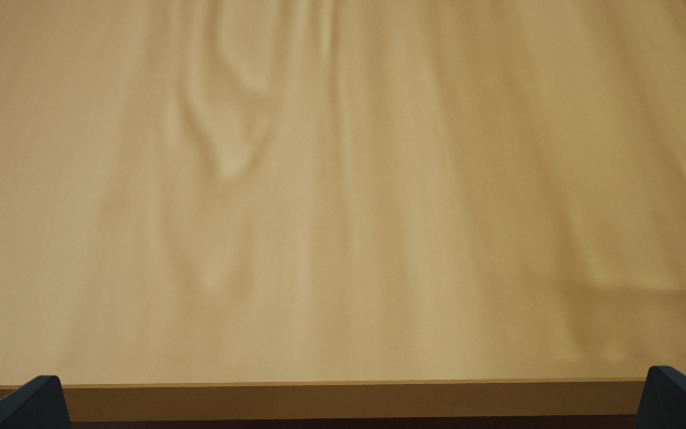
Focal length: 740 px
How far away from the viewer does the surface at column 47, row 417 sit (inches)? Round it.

4 in

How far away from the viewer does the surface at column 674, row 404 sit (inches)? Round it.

4 in

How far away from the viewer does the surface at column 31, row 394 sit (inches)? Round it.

4 in

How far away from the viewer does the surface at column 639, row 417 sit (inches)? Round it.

5 in

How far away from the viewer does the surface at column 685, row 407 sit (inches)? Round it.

4 in

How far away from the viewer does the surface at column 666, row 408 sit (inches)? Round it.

4 in

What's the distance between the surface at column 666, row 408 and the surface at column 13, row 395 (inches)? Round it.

4 in

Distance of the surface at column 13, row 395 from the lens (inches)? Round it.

4 in

